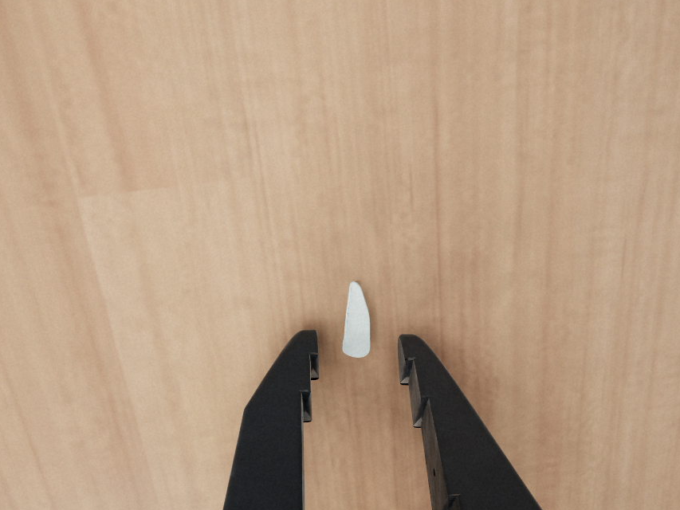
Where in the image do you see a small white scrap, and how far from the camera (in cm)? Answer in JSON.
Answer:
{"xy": [355, 347], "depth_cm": 12.2}

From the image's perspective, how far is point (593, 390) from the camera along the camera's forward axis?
138 mm

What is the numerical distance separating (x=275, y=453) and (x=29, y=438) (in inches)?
3.04

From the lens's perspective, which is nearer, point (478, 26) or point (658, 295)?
point (478, 26)

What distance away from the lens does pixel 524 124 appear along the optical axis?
111 mm

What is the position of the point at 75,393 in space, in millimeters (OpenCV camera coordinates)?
(-67, 35, 121)

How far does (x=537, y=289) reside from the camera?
12.5 centimetres

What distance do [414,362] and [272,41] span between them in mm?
76

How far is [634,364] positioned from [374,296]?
7.7 cm

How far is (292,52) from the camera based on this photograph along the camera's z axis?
0.330ft

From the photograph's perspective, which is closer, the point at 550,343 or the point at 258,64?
the point at 258,64

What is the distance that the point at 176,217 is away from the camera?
4.30 inches

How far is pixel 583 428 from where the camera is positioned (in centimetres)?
14.2

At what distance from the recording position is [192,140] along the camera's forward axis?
0.104 m

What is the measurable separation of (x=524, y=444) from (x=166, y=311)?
0.350 feet

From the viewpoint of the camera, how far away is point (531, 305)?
12.7cm

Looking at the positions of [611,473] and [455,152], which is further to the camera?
[611,473]

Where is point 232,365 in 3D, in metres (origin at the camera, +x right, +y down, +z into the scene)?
(-0.028, 0.028, 0.123)
